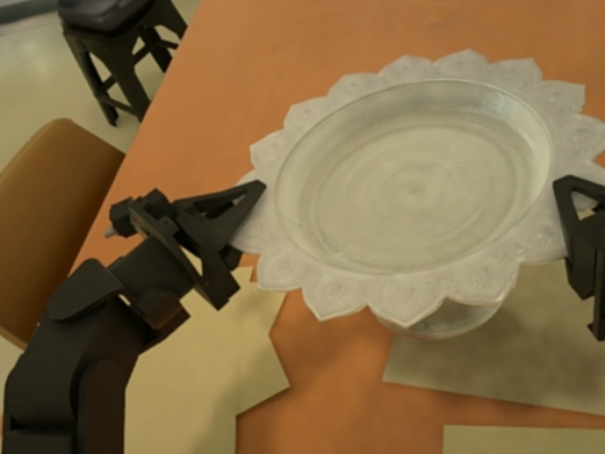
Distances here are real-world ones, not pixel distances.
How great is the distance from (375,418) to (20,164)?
70.7 cm

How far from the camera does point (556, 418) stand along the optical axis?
55.6 cm

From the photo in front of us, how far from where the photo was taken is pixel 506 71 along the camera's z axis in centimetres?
55.3

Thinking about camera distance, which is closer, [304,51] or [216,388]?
[216,388]

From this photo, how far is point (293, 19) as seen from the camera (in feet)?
3.92

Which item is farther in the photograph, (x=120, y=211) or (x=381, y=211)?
(x=120, y=211)

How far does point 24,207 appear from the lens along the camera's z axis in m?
0.99

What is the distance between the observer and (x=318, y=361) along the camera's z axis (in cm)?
67.7

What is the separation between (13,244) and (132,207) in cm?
53.9

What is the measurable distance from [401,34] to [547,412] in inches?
27.18

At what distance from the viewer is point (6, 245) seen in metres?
0.94

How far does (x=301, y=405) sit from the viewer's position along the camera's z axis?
0.65 m

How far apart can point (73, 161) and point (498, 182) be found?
0.78 m

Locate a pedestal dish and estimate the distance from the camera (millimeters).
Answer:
[397,179], 552 millimeters

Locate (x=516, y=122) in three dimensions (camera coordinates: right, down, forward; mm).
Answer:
(181, -88, 533)

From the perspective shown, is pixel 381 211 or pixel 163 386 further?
pixel 163 386

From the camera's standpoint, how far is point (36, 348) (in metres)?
0.46

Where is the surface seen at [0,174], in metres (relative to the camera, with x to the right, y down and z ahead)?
(-0.464, -0.079, 0.982)
